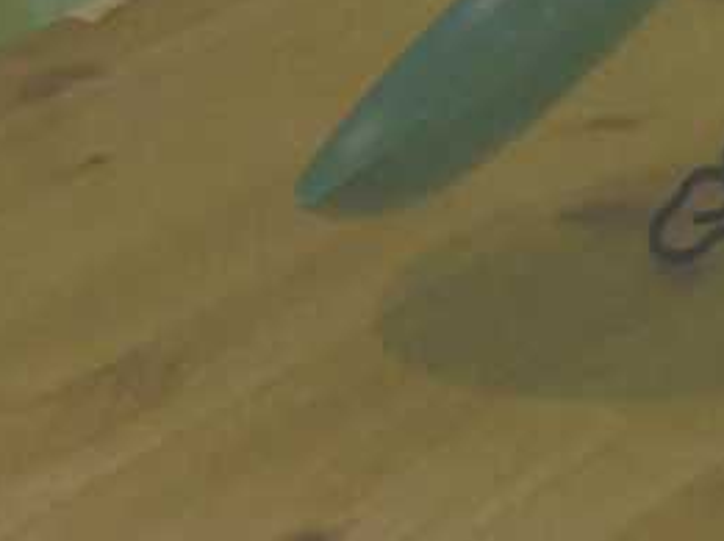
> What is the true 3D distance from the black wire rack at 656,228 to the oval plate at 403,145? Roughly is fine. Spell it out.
Twenty-one centimetres.
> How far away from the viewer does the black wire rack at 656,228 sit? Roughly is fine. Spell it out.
Two hundred eleven centimetres.
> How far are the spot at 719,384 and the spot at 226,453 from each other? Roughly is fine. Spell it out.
Sixteen centimetres.
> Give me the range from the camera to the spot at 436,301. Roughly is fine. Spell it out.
Two hundred eight centimetres.
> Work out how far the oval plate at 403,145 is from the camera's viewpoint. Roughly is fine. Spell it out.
One hundred ninety-two centimetres.
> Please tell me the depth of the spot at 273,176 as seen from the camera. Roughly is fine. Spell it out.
Two hundred seventeen centimetres.
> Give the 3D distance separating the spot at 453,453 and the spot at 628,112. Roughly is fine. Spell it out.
Twenty-nine centimetres.
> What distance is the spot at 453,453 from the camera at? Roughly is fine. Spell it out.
One hundred ninety-eight centimetres.
